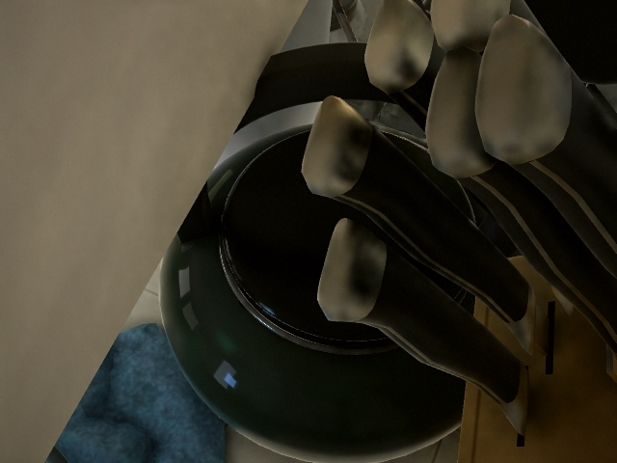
The knife near 358,273 is at a depth of 17 cm.
The image puts pixel 399,50 at a depth of 16 cm.
The depth at pixel 273,204 is 33 cm.
From the lens, pixel 470,76 is about 13 cm away.
